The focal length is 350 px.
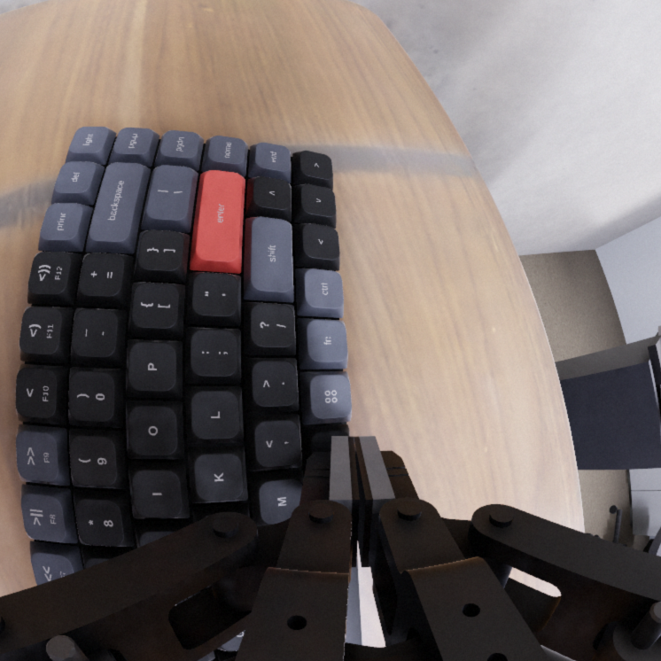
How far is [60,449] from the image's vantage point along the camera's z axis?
79 millimetres

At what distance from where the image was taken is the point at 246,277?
11.7 centimetres

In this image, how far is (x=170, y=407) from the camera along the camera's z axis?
0.10 m

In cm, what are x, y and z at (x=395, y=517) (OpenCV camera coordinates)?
(1.3, 3.7, 6.2)

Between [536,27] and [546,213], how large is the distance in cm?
91.3

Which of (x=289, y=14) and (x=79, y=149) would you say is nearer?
(x=79, y=149)

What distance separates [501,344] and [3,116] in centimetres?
30.3

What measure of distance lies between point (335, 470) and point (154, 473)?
2.08 inches

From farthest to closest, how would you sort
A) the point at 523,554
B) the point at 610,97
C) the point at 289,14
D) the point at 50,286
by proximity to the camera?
the point at 610,97 > the point at 289,14 > the point at 50,286 > the point at 523,554

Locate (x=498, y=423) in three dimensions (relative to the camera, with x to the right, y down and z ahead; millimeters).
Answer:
(88, 49, 167)

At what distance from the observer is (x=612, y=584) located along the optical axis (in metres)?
0.03

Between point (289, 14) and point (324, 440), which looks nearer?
point (324, 440)

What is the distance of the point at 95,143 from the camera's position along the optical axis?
101 mm

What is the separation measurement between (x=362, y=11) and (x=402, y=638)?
405 mm

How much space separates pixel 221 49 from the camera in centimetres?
16.2

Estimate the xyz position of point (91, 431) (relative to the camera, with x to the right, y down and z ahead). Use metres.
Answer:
(-0.071, 0.030, 0.085)

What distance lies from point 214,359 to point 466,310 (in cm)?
13.0

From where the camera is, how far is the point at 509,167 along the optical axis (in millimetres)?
672

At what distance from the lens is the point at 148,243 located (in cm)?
10.3

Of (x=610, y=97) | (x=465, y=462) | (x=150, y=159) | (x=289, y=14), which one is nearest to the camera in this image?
(x=150, y=159)

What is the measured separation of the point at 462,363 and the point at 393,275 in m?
0.06

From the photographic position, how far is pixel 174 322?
0.332 ft

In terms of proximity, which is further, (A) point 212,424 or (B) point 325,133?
(B) point 325,133
